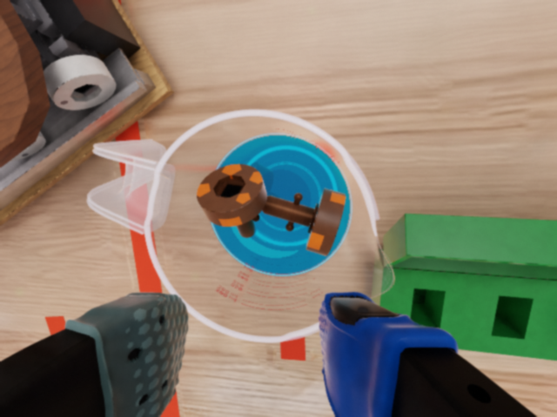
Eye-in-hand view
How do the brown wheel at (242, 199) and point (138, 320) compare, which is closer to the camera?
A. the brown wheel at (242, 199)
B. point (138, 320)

B.

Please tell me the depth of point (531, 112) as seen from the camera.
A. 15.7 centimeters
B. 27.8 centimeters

A.

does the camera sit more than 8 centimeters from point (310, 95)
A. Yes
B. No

A.

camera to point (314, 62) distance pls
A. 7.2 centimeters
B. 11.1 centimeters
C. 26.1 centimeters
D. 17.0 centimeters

D.

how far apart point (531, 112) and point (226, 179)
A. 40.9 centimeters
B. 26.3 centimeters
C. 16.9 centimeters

C.

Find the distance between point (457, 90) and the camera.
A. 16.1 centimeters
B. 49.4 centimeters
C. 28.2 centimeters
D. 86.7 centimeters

A.

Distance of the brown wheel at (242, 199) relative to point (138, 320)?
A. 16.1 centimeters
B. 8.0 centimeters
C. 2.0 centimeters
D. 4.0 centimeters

B.

